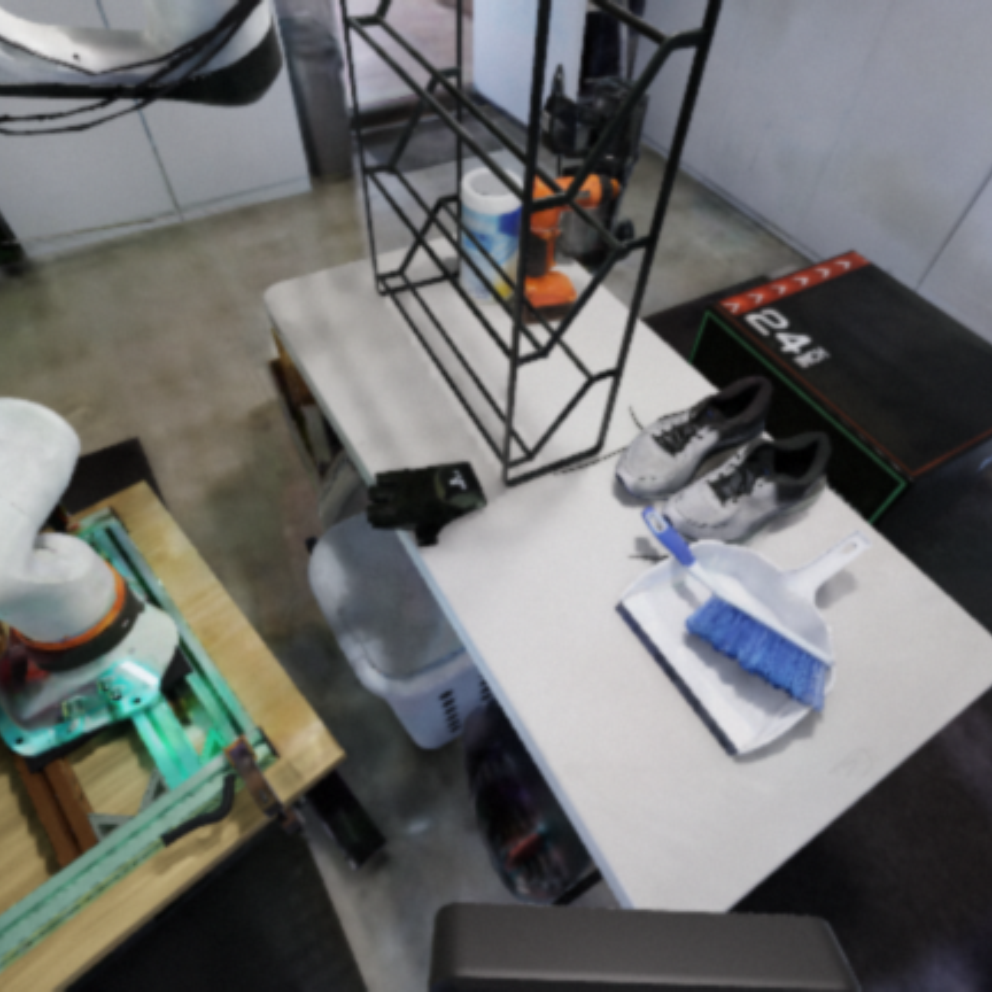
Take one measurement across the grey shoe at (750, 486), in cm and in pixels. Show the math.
Actual size ≈ 10.4 cm
Opposite edges: (732, 457), (771, 519)
Size in pixels = √((771 - 732)² + (519 - 457)²) = 73 px
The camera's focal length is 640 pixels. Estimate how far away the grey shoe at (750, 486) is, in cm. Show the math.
Depth = focal length × actual size / size in pixels = 640 × 10.4 / 73 = 91.2 cm
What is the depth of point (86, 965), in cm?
71.4
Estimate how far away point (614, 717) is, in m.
0.771
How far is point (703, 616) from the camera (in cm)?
80.7
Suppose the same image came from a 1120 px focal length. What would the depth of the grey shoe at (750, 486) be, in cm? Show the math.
Depth = focal length × actual size / size in pixels = 1120 × 10.4 / 73 = 159.6 cm
